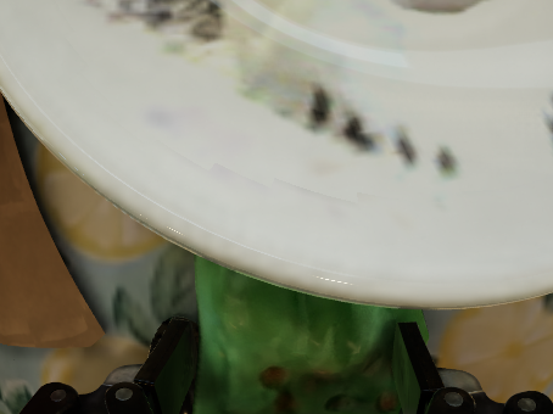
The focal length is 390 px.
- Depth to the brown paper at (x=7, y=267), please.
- 14.1cm from the camera.
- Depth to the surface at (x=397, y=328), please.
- 12.5cm from the camera.
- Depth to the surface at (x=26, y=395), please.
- 15.2cm from the camera.
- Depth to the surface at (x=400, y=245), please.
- 8.5cm from the camera.
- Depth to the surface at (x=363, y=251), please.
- 8.2cm from the camera.
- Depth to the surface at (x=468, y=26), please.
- 12.8cm from the camera.
